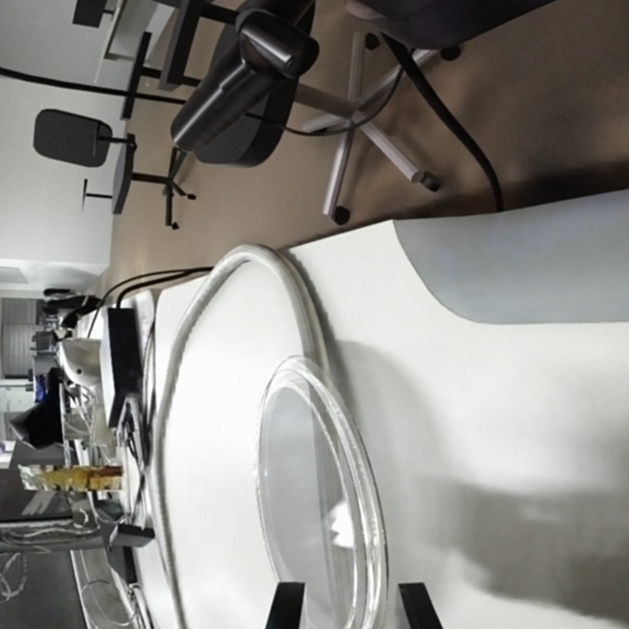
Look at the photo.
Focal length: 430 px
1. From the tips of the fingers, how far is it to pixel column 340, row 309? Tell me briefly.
approx 104 millimetres
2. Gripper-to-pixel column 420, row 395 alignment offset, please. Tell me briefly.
About 21 millimetres right and 54 millimetres up.
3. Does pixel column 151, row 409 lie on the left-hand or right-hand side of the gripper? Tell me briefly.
Hmm, left.
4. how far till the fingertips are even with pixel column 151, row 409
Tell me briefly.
About 302 millimetres along the axis.
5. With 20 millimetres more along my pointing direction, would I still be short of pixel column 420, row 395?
Yes
